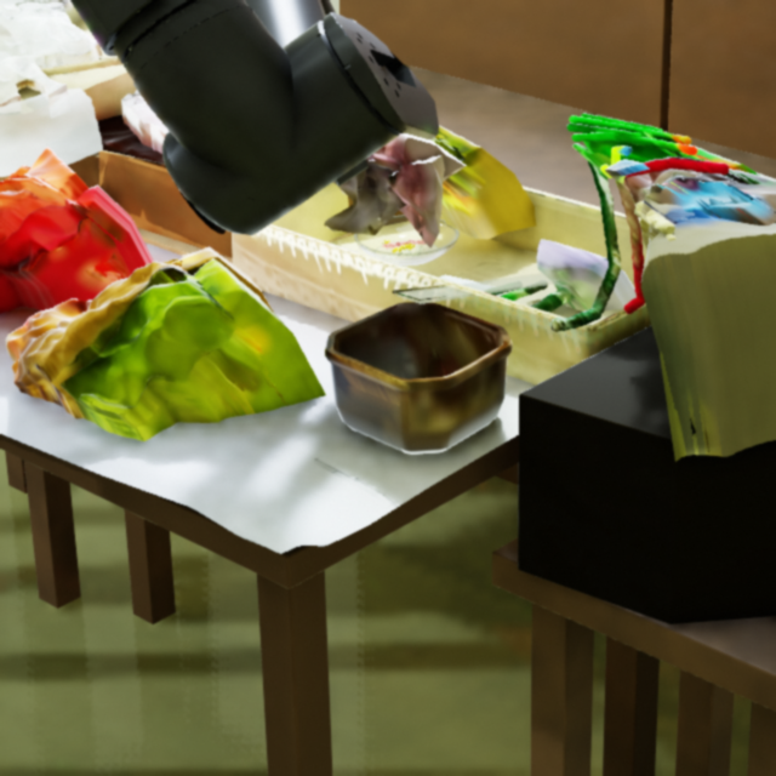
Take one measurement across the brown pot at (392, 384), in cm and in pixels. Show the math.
Actual size ≈ 13.4 cm
Edges: (329, 363), (505, 392)
Size in pixels = √((505 − 329)² + (392 − 363)²) = 178 px
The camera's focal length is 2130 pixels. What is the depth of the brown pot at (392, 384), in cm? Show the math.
Distance from the camera = focal length × actual size / size in pixels = 2130 × 13.4 / 178 = 160.3 cm
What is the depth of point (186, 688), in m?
2.322
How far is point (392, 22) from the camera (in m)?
2.568
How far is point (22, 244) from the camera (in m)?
1.759
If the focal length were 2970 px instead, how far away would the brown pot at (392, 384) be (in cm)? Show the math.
Distance from the camera = focal length × actual size / size in pixels = 2970 × 13.4 / 178 = 223.6 cm
